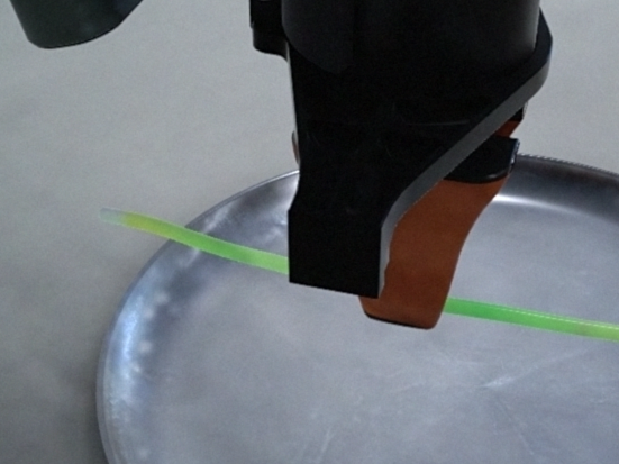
How far from the camera would you say the spot at pixel (x=375, y=239) is?
A. 12.7 centimetres
B. 3.5 centimetres
C. 6.6 centimetres
D. 24.3 centimetres
Answer: D
How far away from the viewer does the spot at pixel (x=469, y=188) sit?
A. 18.8 centimetres
B. 29.7 centimetres
Answer: B
I'd like the distance from the camera to the long thin green stalk at (x=571, y=326).
A. 22.4 centimetres
B. 34.9 centimetres
Answer: B
Taking 23 centimetres as the threshold, is the spot at pixel (x=238, y=281) beyond it from the camera?
A. Yes
B. No
Answer: A
Camera-to-spot at pixel (x=115, y=182) range?
A. 109.5 centimetres
B. 51.6 centimetres
C. 232.5 centimetres
Answer: B
